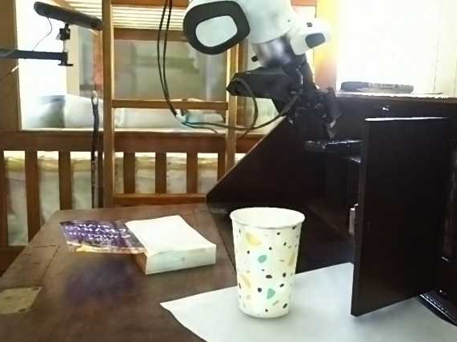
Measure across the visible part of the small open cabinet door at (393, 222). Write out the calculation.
Physical size ≈ 22.3 cm
Edge pixels: (386, 306), (404, 118)
Apparent size = sqrt((404 - 386)^2 + (306 - 118)^2) = 189 px
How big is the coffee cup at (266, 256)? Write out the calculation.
Physical size ≈ 13.4 cm
Edge pixels: (266, 207), (266, 317)
Apparent size = 317 - 207 = 110 px
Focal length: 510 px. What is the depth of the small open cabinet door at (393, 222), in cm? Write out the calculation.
Depth = focal length * physical size / apparent size = 510 * 22.3 / 189 = 60.2 cm
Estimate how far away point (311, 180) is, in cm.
120.1
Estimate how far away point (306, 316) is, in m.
0.591
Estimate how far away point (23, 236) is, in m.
1.655
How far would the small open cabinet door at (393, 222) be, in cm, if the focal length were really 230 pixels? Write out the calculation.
Depth = focal length * physical size / apparent size = 230 * 22.3 / 189 = 27.1 cm
